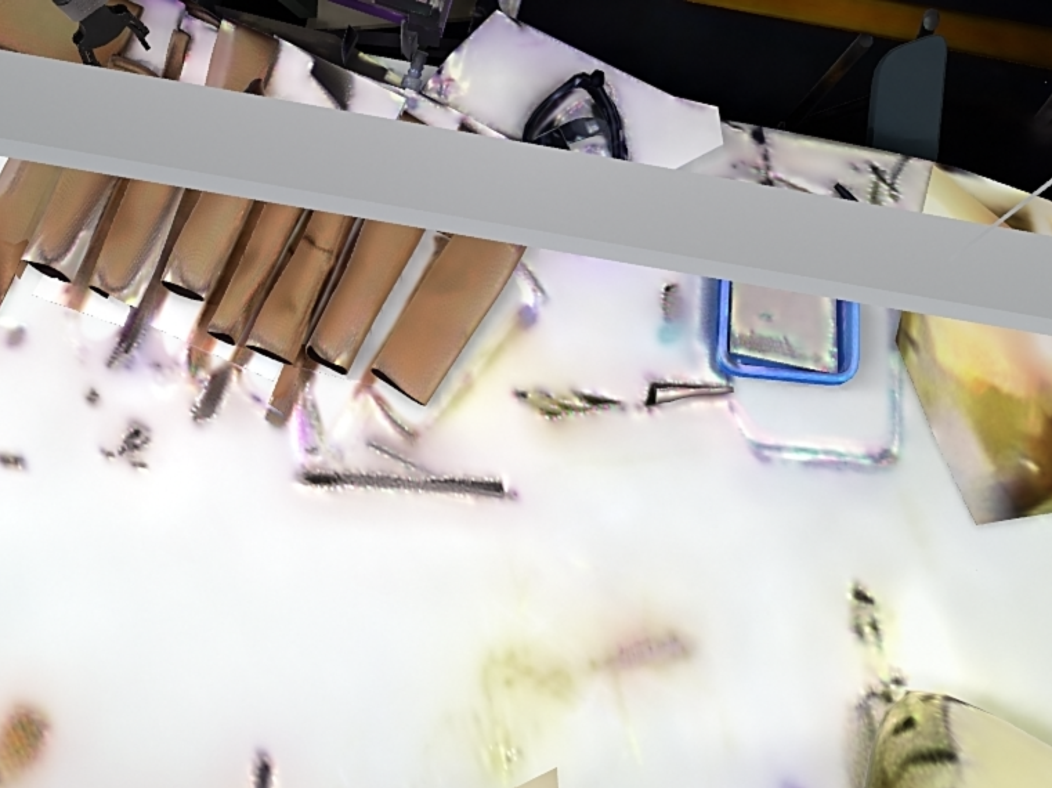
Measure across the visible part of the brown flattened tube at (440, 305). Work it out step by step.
Physical size ≈ 10.5 cm
Edge pixels: (417, 290), (476, 328)
Size in the image = sqrt((476 - 417)^2 + (328 - 290)^2) = 70 px
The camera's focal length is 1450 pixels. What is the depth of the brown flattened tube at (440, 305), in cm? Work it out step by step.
Depth = focal length * physical size / size in the image = 1450 * 10.5 / 70 = 217.5 cm
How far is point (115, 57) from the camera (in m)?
2.162
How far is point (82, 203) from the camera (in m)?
2.113
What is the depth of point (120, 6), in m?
2.053
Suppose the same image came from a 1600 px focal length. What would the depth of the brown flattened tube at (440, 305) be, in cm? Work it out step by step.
Depth = focal length * physical size / size in the image = 1600 * 10.5 / 70 = 240.0 cm
